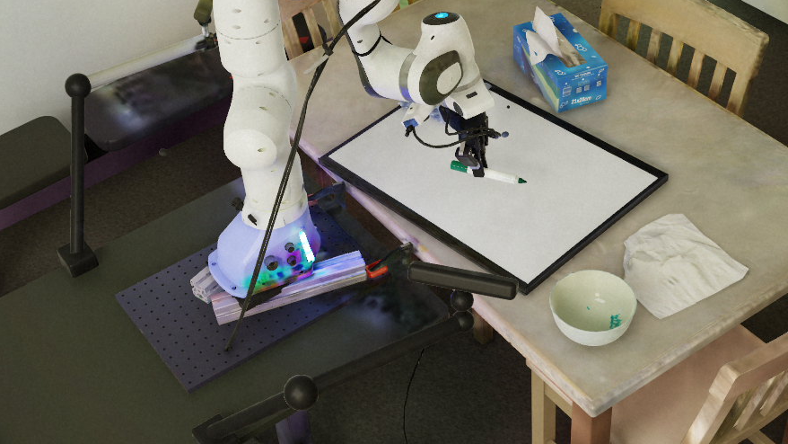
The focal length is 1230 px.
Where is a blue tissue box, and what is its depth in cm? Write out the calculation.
Location: (563, 91)
Opposite edges: (533, 84), (586, 40)
Size in pixels = √((586 - 533)² + (84 - 40)²) = 69 px
Real size ≈ 15.0 cm
Depth = focal length × real size / size in pixels = 1230 × 15.0 / 69 = 267.4 cm
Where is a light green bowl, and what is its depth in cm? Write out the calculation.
Location: (593, 316)
Opposite edges: (553, 287), (629, 325)
Size in pixels = √((629 - 553)² + (325 - 287)²) = 85 px
Real size ≈ 15.2 cm
Depth = focal length × real size / size in pixels = 1230 × 15.2 / 85 = 220.0 cm
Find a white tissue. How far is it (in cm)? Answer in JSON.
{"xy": [547, 30], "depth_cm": 270.1}
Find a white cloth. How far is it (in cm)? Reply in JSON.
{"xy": [679, 269], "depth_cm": 229.1}
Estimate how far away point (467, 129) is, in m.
2.246
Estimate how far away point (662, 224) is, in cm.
238.8
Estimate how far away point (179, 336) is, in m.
2.325
